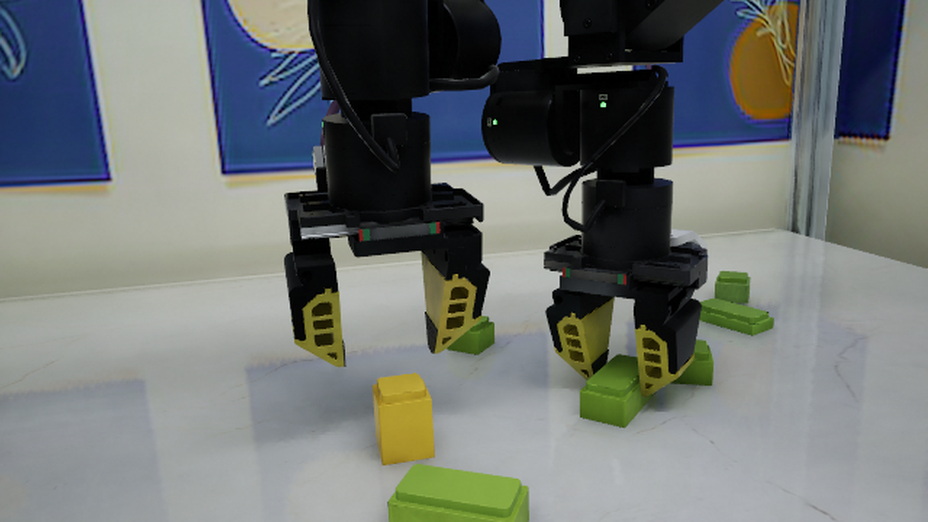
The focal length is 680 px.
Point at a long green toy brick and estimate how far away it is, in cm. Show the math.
Position in the image: (611, 395)
Endpoints: (594, 374), (637, 412)
Size in pixels = sqrt((637 - 594)**2 + (412 - 374)**2) = 57 px
True size ~ 3.6 cm
Depth = focal length * true size / size in pixels = 680 * 3.6 / 57 = 42.9 cm
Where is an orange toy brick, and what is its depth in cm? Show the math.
Position in the image: (405, 429)
Endpoints: (400, 375), (407, 462)
Size in pixels = sqrt((407 - 400)**2 + (462 - 375)**2) = 87 px
True size ~ 5.1 cm
Depth = focal length * true size / size in pixels = 680 * 5.1 / 87 = 39.9 cm
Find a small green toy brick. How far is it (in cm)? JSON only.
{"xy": [734, 293], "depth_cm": 67.3}
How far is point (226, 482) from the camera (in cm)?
39.2
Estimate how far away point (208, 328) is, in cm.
66.4
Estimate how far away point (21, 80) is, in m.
0.770
